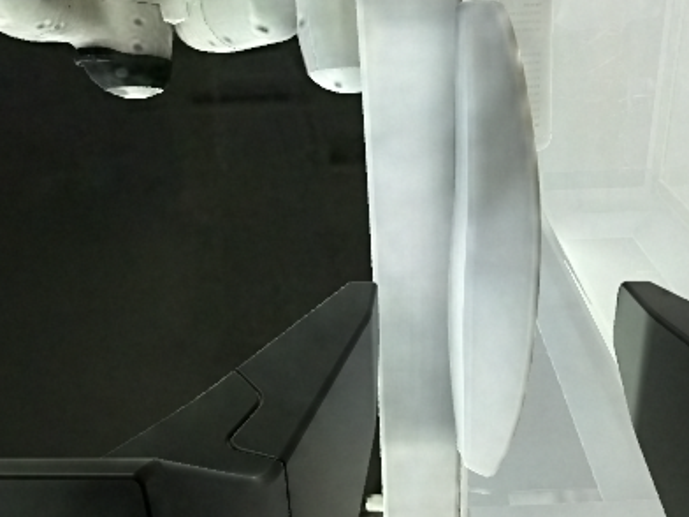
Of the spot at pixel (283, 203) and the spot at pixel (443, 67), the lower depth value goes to the spot at pixel (443, 67).
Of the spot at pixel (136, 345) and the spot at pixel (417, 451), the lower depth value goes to the spot at pixel (417, 451).
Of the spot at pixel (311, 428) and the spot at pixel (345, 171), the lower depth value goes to the spot at pixel (311, 428).
